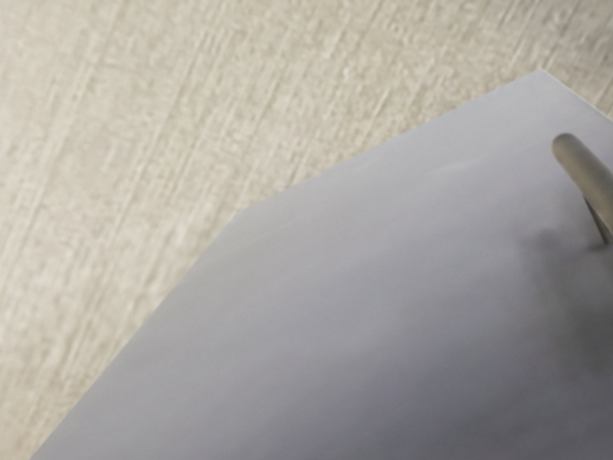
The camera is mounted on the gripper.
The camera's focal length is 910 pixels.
**Would you say the spot at pixel (405, 359) sits under 28 inches away from the camera?
(A) No
(B) Yes**
(B) Yes

**Can you tell how far the spot at pixel (412, 455) is from the camera?
(A) 5.0 inches
(B) 9.3 inches
(C) 2.7 inches**
(B) 9.3 inches

**The spot at pixel (405, 403) to the spot at pixel (273, 213), how far?
(A) 44.5 inches
(B) 68.5 inches
(C) 28.9 inches
(D) 18.8 inches**
(D) 18.8 inches

